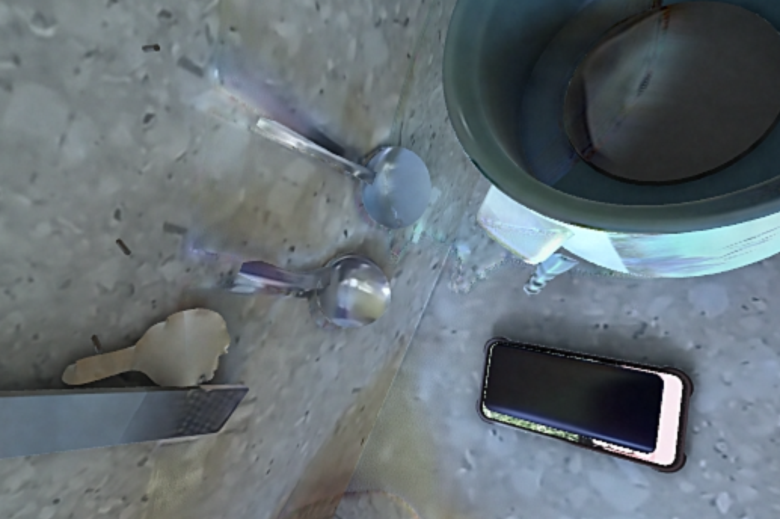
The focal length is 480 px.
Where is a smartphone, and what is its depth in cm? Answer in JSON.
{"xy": [678, 382], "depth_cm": 39.0}
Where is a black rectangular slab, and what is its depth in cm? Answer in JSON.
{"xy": [558, 396], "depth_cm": 42.8}
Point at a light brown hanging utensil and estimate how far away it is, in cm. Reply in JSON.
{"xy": [165, 344], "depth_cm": 27.8}
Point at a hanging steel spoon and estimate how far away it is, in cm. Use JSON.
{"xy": [341, 287], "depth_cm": 40.0}
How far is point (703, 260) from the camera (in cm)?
31.6
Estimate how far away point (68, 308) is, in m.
0.239
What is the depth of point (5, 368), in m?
0.226
